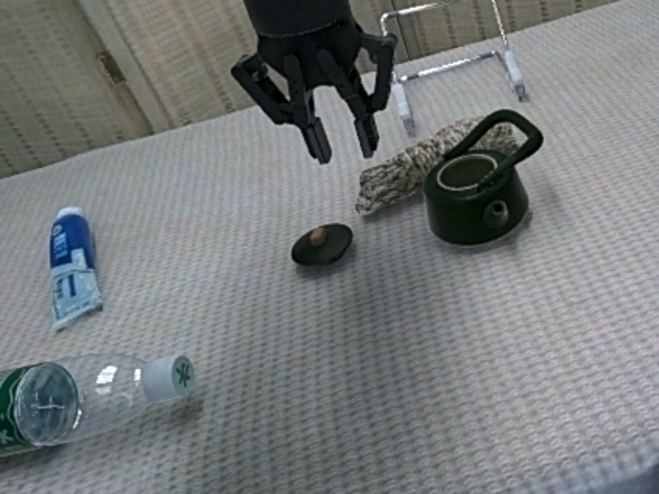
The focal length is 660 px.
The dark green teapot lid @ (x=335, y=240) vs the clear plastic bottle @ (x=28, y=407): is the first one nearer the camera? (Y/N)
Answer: N.
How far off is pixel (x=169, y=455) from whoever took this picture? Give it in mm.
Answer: ~543 millimeters.
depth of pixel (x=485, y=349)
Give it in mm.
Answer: ~493 millimeters.
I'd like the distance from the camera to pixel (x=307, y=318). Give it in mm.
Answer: ~605 millimeters.
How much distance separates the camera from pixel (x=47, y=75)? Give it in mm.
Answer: ~1111 millimeters.
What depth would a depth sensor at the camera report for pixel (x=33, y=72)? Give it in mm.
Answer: ~1115 millimeters.
